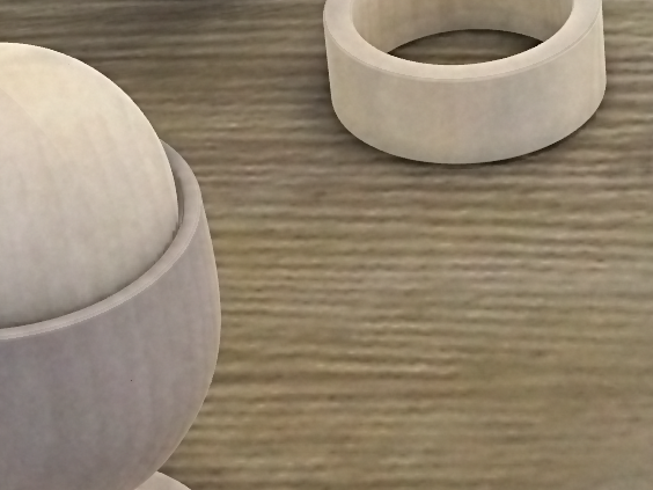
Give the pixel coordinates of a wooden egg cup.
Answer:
(43, 399)

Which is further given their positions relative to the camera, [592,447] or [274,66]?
[274,66]

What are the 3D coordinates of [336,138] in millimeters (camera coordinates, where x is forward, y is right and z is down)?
(579, 1, -16)

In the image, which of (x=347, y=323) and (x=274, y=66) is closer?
(x=347, y=323)

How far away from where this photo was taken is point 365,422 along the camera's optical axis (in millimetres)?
522

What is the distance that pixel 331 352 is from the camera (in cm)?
53.6

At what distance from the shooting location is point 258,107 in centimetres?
58.8

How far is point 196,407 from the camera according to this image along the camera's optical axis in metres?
0.470

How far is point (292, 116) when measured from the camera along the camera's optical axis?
585 millimetres

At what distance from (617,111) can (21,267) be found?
0.509 ft

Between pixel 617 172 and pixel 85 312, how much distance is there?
0.450ft

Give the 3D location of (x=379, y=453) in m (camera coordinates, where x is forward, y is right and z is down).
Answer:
(0.517, 0.007, 0.028)

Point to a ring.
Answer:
(572, 83)

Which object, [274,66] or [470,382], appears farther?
[274,66]

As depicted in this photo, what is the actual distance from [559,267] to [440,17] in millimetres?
65

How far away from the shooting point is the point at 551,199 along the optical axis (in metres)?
0.561

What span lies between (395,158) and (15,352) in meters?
0.136

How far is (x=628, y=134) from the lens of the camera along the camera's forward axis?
573 millimetres

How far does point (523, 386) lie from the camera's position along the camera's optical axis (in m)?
0.526
